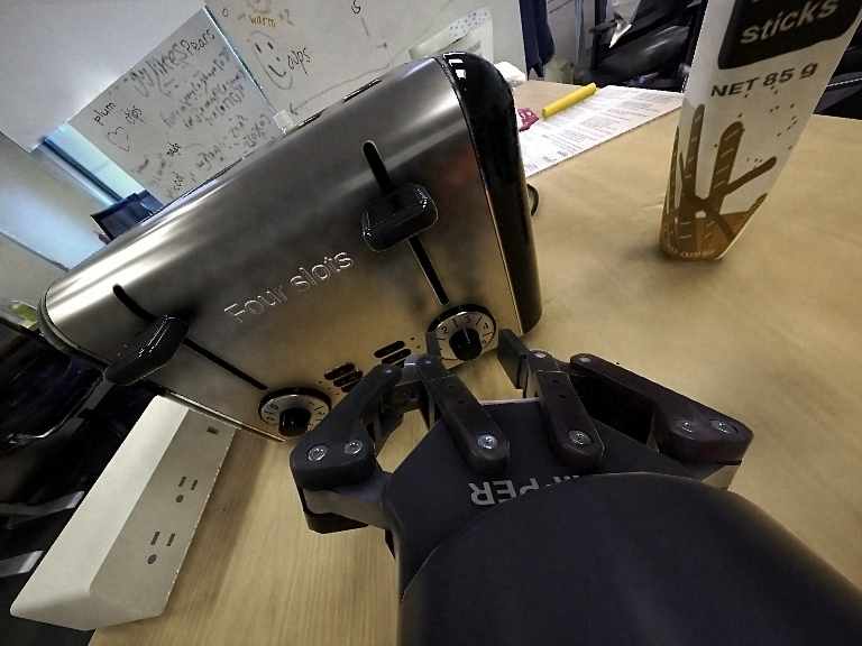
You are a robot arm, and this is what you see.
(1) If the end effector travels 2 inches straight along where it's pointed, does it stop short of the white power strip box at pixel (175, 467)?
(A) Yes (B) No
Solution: B
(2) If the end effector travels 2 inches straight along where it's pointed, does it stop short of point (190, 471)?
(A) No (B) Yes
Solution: A
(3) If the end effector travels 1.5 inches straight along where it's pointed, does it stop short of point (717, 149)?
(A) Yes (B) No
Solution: B
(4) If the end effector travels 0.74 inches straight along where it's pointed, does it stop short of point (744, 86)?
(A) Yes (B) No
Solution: B
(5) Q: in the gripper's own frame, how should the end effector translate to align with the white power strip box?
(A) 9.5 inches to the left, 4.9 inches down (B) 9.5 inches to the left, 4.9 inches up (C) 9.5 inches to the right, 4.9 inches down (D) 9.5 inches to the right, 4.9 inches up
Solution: A
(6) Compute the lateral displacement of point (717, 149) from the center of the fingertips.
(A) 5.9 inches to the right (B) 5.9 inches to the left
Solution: A
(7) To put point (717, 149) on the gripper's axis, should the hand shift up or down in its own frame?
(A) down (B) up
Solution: B
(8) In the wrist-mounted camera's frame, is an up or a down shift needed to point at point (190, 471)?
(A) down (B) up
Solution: A
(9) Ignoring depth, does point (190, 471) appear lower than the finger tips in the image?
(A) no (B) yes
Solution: B
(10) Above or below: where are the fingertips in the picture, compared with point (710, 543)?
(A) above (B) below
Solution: A
